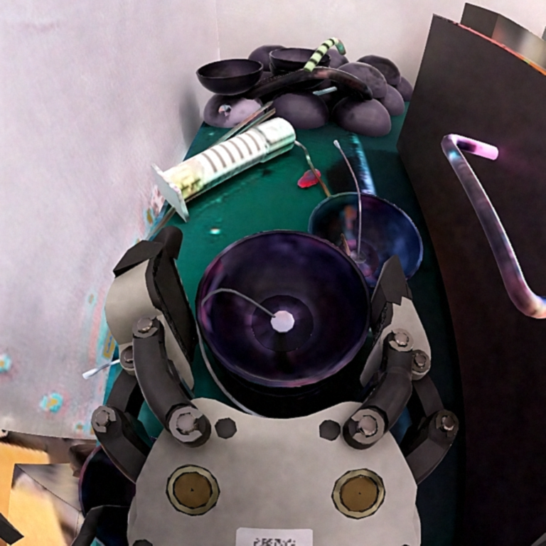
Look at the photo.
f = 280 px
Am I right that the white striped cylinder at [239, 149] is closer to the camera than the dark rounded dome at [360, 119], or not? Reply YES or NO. YES
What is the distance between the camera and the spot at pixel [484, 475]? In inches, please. about 3.7 inches
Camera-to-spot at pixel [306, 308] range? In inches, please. about 5.8 inches
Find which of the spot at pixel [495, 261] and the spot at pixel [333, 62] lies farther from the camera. the spot at pixel [333, 62]
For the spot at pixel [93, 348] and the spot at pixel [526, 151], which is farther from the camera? the spot at pixel [93, 348]
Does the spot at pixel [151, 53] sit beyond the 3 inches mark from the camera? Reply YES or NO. YES
